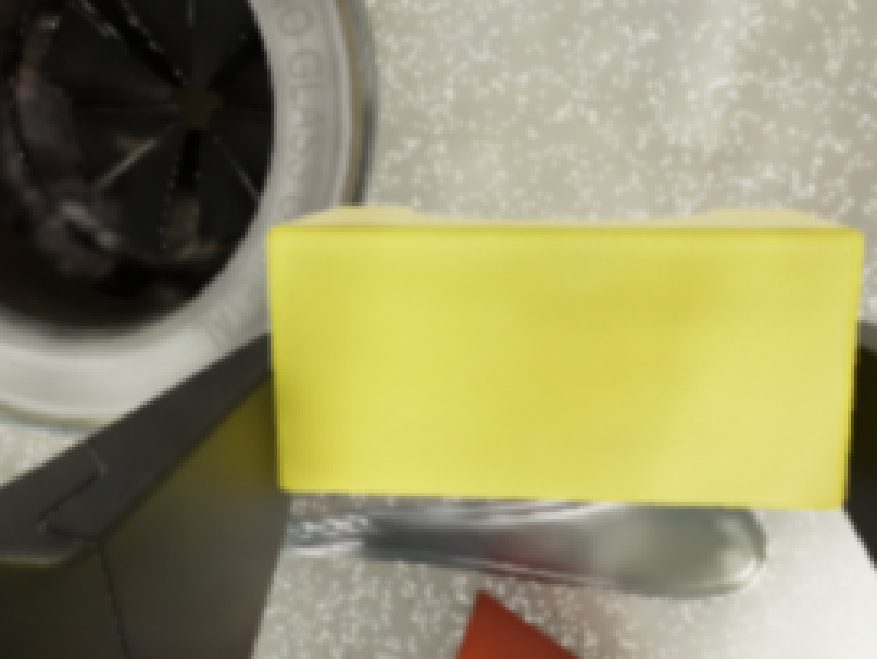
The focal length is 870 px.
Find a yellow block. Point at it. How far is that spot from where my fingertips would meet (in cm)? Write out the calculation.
Where the fingertips would meet: at (532, 363), depth ≈ 11.1 cm
Yellow block: at (431, 327), depth ≈ 9.0 cm
Ahead = object depth − fingertip depth = 9.0 − 11.1 = -2.1 cm
Right of the fingertips ≈ -1.2 cm
Down from the fingertips ≈ -0.6 cm
Total distance = √(ahead² + right² + down²) = √((-2.1)² + (-1.2)² + (-0.6)²) = 2.5 cm
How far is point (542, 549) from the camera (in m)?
0.15
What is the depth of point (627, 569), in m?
0.14
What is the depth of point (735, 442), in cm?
8.9
